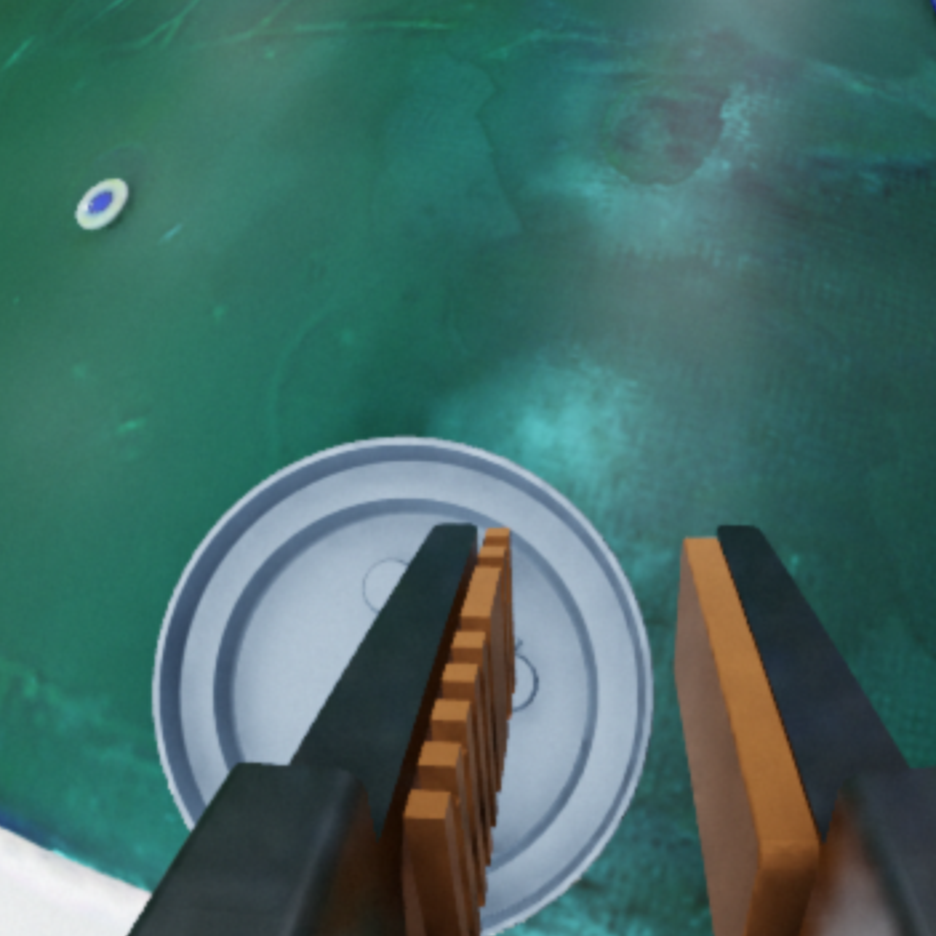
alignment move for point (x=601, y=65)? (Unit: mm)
Aiming the tool tip at point (x=601, y=65) without moving forward requires 2 mm to the right and 71 mm up.
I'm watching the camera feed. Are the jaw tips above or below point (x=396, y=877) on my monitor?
In the 2D image, the jaw tips are above point (x=396, y=877).
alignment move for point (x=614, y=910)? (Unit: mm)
Aiming the tool tip at point (x=614, y=910) without moving forward requires 4 mm to the right and 70 mm down.
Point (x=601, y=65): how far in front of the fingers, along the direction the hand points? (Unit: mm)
Along the tool axis, point (x=601, y=65) sits beyond the tool tip by 134 mm.
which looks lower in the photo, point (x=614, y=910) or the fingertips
In the photo, point (x=614, y=910) appears lower than the fingertips.
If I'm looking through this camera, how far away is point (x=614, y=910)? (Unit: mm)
Point (x=614, y=910) appears at a camera distance of 124 mm.
